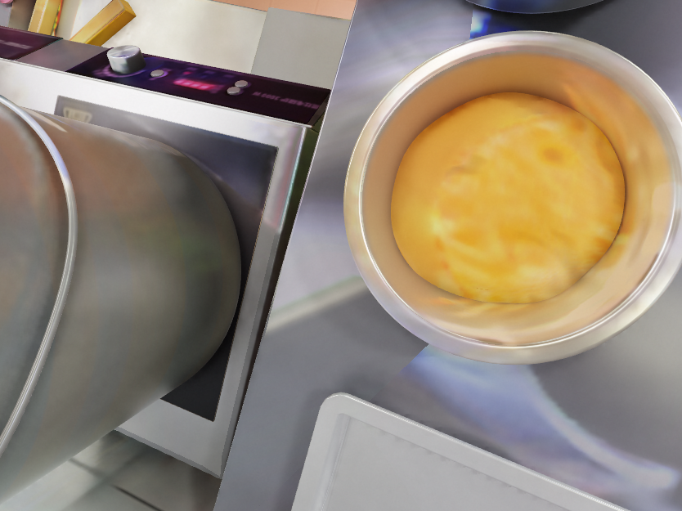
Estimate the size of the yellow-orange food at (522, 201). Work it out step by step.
Physical size ≈ 15.2 cm
Edges: (396, 176), (621, 221)
Size in the image = sqrt((621 - 396)^2 + (221 - 176)^2) = 229 px
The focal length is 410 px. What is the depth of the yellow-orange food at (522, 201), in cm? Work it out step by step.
Distance = focal length * physical size / size in the image = 410 * 15.2 / 229 = 27.2 cm
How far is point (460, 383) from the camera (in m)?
0.324
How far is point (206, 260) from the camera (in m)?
0.364
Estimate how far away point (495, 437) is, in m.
0.317
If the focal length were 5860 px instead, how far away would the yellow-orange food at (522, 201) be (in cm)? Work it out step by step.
Distance = focal length * physical size / size in the image = 5860 * 15.2 / 229 = 389.0 cm
